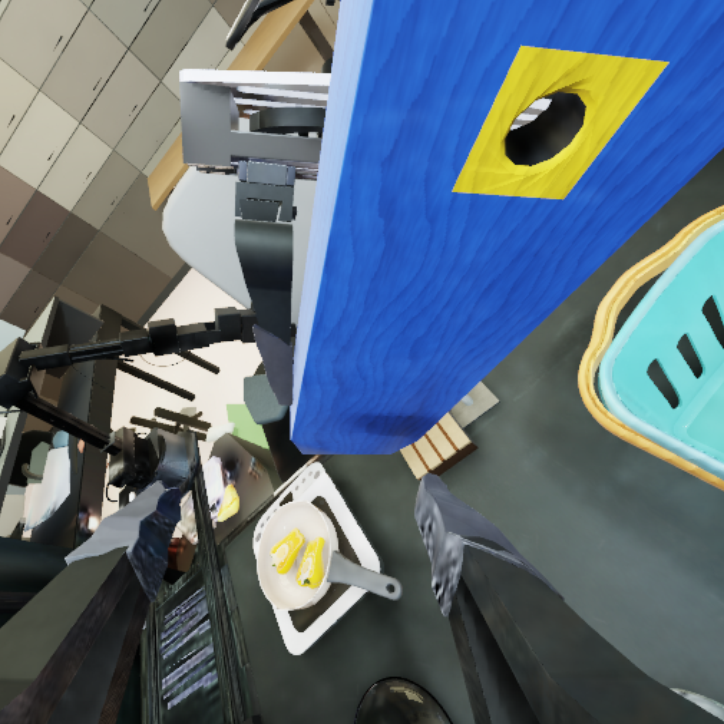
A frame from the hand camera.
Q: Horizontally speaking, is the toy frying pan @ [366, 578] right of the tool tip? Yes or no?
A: Yes
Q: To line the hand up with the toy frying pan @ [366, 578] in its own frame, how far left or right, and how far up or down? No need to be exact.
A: 2 inches right / 11 inches down
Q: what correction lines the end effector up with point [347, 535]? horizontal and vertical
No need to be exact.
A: 2 inches right / 12 inches down
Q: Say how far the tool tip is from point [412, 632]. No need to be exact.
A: 15 inches
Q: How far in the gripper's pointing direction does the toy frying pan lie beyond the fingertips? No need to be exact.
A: 6 inches
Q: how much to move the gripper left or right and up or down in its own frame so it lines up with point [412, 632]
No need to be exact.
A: 4 inches right / 13 inches down
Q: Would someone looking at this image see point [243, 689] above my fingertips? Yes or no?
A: No
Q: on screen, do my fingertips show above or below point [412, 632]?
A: Above
